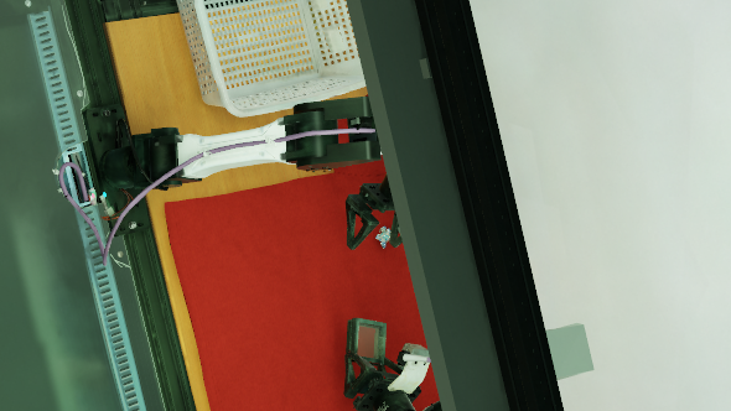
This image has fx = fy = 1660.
Report the point-to-point distance between the white basket seen at (328, 84) and pixel (420, 136). approx. 1.13 m
How much distance separates the camera from the white basket seen at (328, 84)? approx. 2.82 m
What's the range from the camera to pixel (420, 136)? approx. 1.70 m
Compute the norm of the vector from pixel (532, 135) to the dark green box seen at (374, 336). approx. 0.52 m
